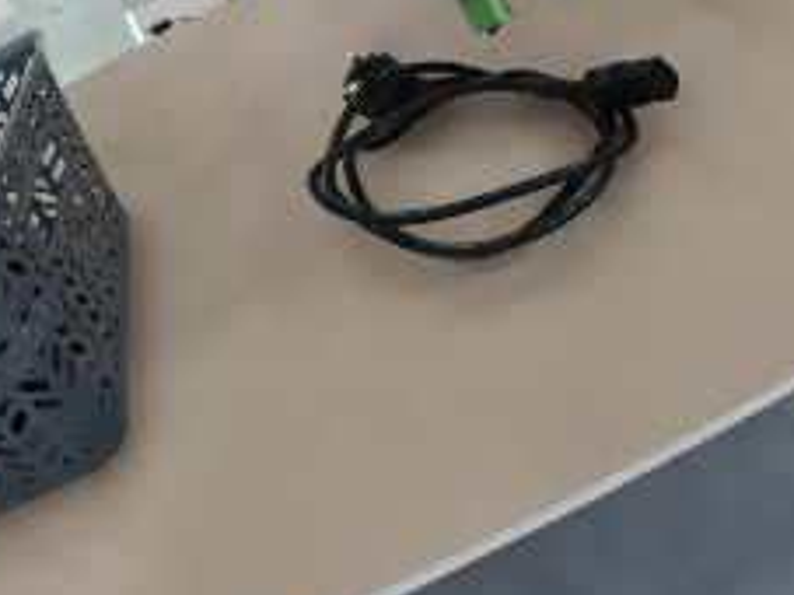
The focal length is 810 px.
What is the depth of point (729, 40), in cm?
43.9
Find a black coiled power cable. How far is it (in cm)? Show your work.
Pixel: (376, 99)
Opposite edges: (325, 156), (618, 160)
Size in pixels = sqrt((618 - 325)^2 + (160 - 156)^2) = 293 px
True size ≈ 13.7 cm
Depth = focal length * true size / size in pixels = 810 * 13.7 / 293 = 37.9 cm
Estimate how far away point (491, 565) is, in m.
1.25
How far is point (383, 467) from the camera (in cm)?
30.0
